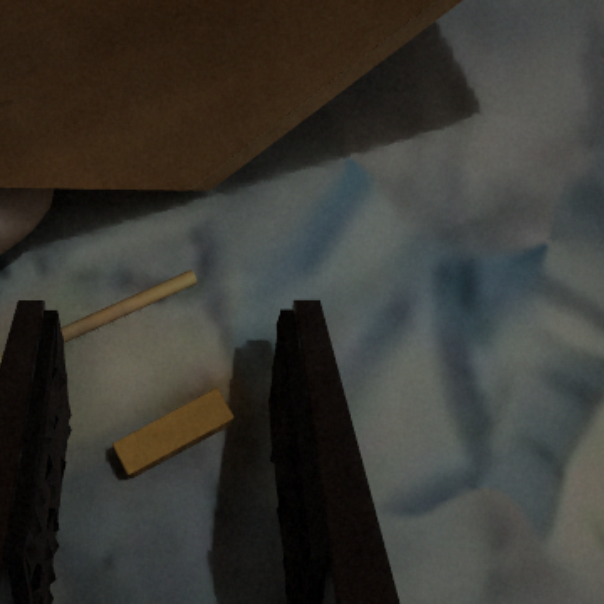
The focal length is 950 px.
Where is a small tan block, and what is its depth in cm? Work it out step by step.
Pixel: (135, 462)
Endpoints: (121, 461), (227, 404)
Size in the image = √((227 - 121)² + (461 - 404)²) = 120 px
Actual size ≈ 2.0 cm
Distance = focal length × actual size / size in the image = 950 × 2.0 / 120 = 15.8 cm
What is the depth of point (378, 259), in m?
0.173
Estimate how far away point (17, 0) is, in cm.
9.8
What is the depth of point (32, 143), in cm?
12.9
